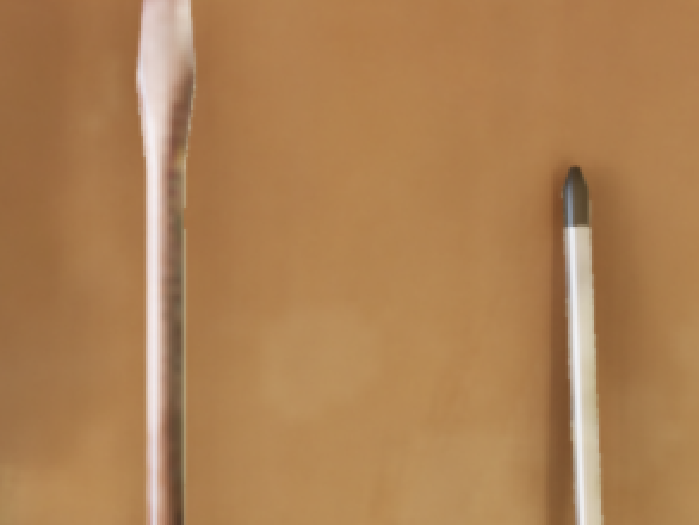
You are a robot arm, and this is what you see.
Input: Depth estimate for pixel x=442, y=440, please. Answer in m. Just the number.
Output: 0.171
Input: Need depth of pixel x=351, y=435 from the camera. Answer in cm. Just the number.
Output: 16.9
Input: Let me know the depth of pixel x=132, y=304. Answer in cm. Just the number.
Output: 16.4
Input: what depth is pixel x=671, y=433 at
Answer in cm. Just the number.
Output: 17.6
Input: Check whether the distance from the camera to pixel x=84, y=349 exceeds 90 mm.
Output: yep
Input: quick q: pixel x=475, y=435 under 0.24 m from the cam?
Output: yep
